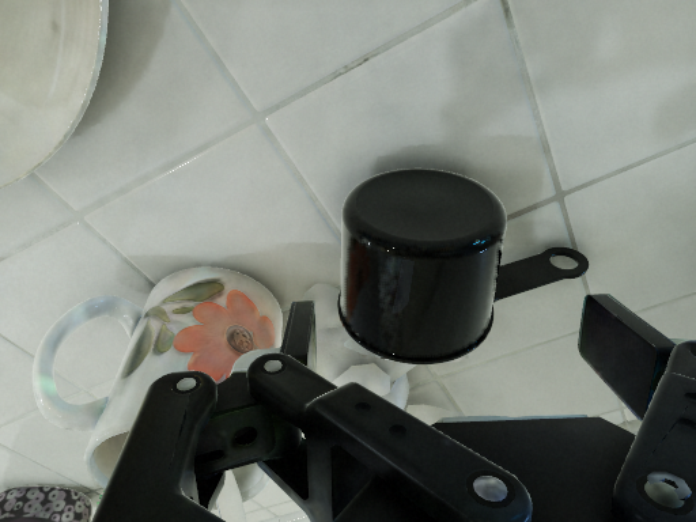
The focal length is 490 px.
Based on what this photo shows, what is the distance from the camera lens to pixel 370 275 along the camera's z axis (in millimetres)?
202

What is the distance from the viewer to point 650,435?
3.19 inches

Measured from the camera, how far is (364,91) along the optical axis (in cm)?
21.6

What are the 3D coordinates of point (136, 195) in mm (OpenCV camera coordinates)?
(-106, -33, 246)

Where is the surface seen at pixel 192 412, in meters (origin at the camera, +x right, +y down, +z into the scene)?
(-0.031, 0.030, 0.098)

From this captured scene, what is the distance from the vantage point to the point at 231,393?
11.2cm

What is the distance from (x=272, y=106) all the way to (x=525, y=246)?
15.7 cm

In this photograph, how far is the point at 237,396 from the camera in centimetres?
11.1

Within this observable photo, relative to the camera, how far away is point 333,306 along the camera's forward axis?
29.1 cm

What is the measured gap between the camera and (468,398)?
1.216 ft

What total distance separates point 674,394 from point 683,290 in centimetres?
25.6

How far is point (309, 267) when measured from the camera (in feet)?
0.92

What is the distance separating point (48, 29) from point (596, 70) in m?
0.22

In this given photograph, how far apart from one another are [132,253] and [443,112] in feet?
0.59

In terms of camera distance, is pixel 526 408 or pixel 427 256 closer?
pixel 427 256

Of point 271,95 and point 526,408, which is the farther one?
point 526,408

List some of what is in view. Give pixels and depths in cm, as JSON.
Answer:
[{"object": "small black pot", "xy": [432, 295], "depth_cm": 19.7}]

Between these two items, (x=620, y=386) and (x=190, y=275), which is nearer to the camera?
(x=620, y=386)
